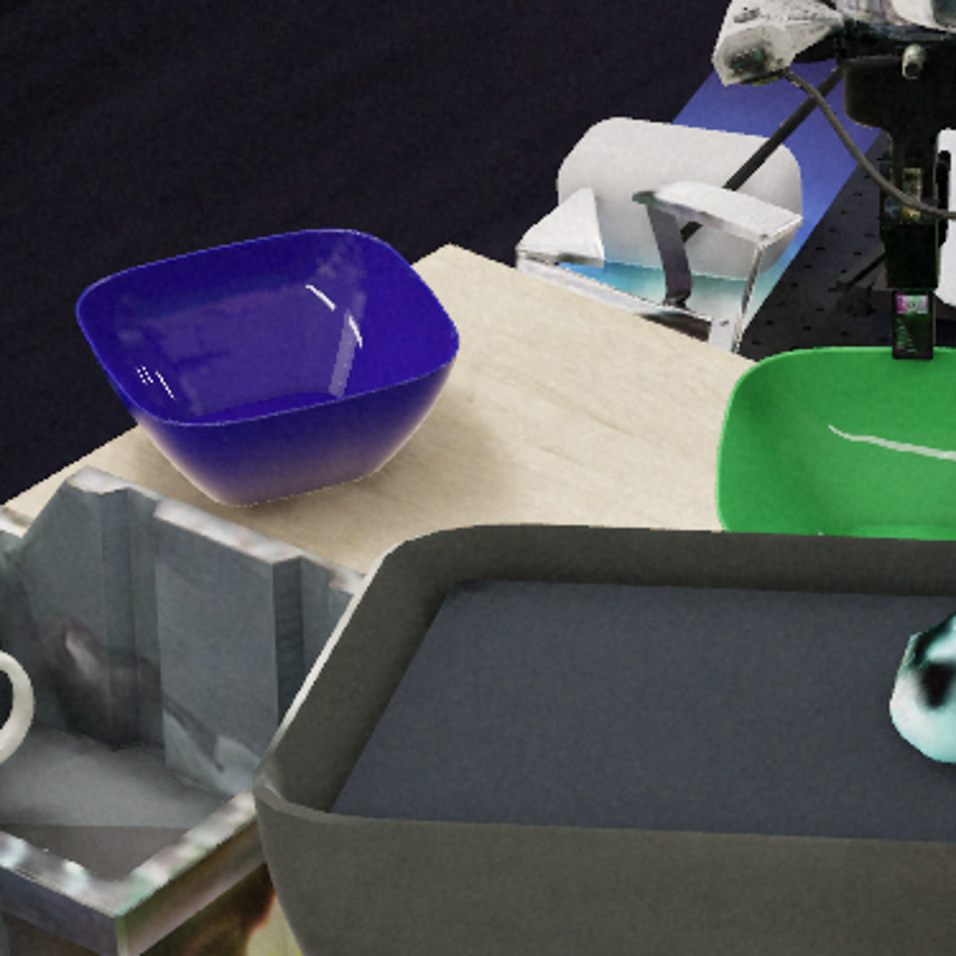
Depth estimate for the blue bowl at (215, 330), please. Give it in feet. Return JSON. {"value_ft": 10.3}
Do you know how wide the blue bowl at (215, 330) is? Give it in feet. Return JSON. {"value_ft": 0.7}
